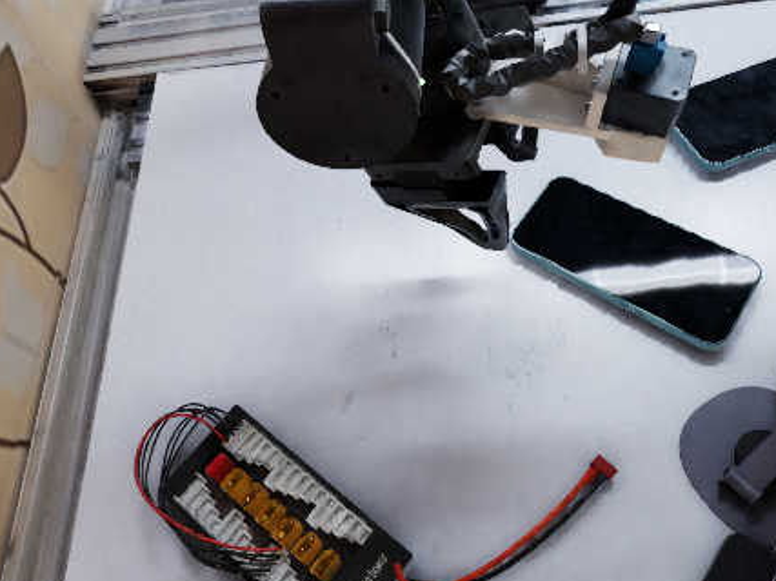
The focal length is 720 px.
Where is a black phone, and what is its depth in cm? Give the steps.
Position in the image: (602, 226)
Edge pixels: (530, 205), (743, 311)
Size in pixels = sqrt((743 - 530)^2 + (311 - 205)^2) = 238 px
Real size: about 14.5 cm
Distance = focal length * real size / size in pixels = 720 * 14.5 / 238 = 43.9 cm
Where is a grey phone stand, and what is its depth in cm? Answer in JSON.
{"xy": [753, 491], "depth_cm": 37.7}
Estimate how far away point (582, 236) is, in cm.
47.9
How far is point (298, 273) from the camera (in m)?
0.51
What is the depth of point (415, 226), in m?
0.51
